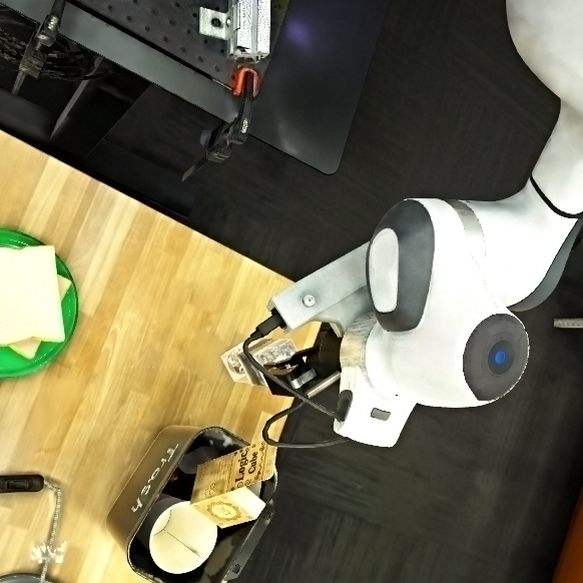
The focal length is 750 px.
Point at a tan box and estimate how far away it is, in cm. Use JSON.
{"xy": [227, 500], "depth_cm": 87.7}
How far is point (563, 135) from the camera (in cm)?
60.0
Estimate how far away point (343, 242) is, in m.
1.97
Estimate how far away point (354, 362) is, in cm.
70.1
